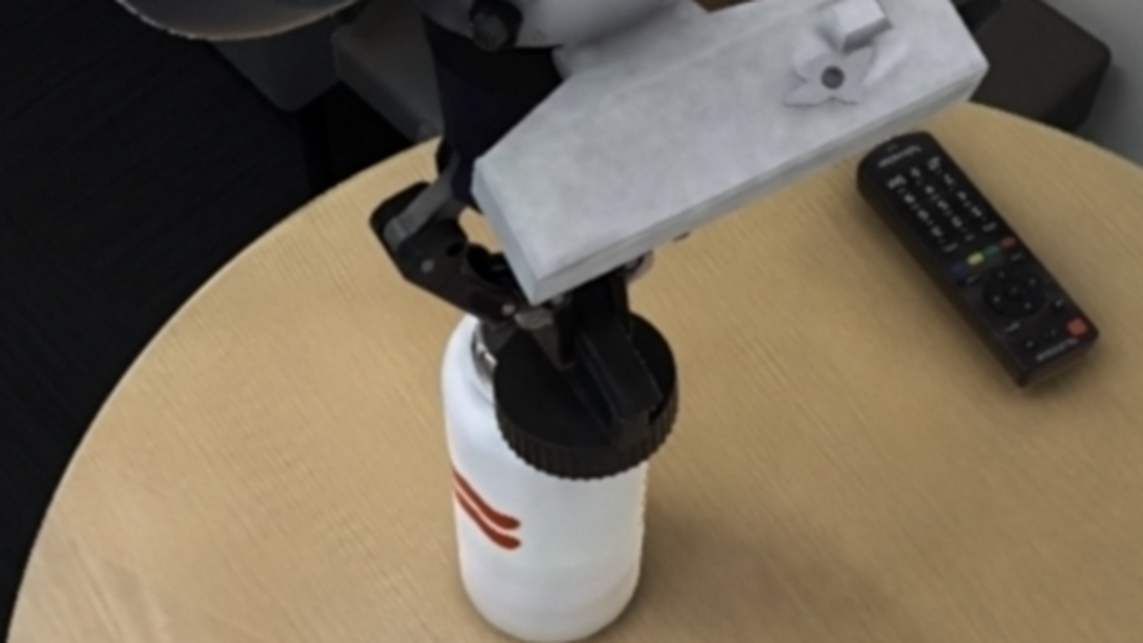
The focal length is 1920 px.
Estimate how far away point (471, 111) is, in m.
0.554
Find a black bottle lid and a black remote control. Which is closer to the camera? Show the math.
Black bottle lid: at (607, 433), depth ≈ 69.1 cm
Black remote control: at (904, 182), depth ≈ 103.3 cm
Comparison: 69.1 < 103.3
Answer: black bottle lid
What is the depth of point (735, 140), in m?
0.488
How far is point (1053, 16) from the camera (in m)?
1.436
